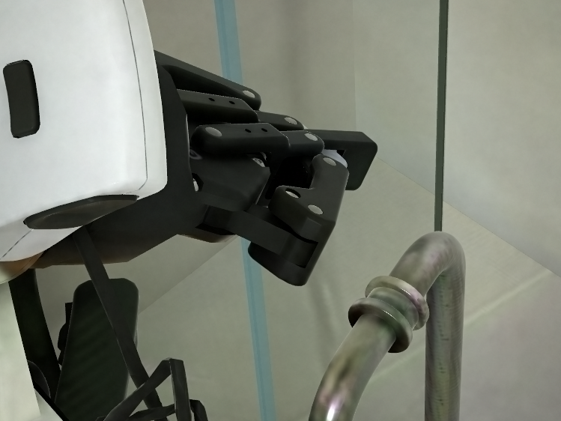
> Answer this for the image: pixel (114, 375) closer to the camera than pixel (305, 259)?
no
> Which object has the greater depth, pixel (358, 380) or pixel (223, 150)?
pixel (358, 380)
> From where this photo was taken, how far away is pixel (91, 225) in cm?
approximately 50.4 cm
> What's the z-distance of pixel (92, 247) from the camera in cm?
approximately 50.1 cm
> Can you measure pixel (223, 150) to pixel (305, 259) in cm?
approximately 4.7 cm
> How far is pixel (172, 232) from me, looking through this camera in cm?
approximately 53.3 cm
